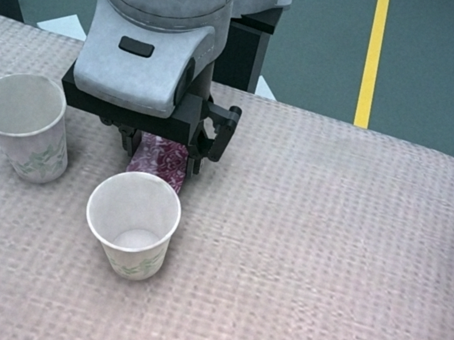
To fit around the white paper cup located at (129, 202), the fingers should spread 6.9 centimetres.
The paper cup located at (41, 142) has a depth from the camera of 40.0 centimetres.
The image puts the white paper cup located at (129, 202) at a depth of 40.5 centimetres.
